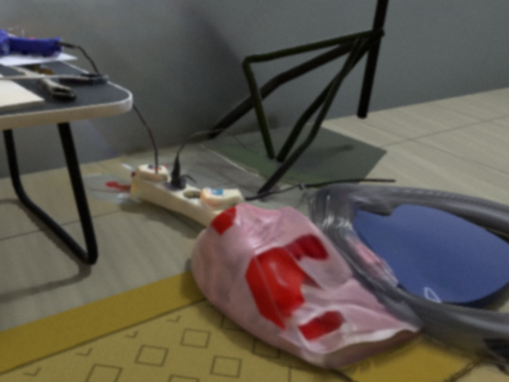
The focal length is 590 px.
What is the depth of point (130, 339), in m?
0.683
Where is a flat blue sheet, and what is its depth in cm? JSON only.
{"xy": [414, 260], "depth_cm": 85.1}
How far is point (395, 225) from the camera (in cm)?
91.8
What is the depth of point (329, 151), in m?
1.386
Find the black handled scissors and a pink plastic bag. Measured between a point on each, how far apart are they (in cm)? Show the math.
Black handled scissors: pixel (63, 93), depth ≈ 69.3 cm
Pink plastic bag: pixel (350, 314), depth ≈ 70.7 cm
Difference in the image plane ≈ 43.3 cm
Depth difference = 70.7 − 69.3 = 1.4 cm
Distance = √(difference in the image plane² + depth difference²) = √(43.3² + 1.4²) = 43.3 cm
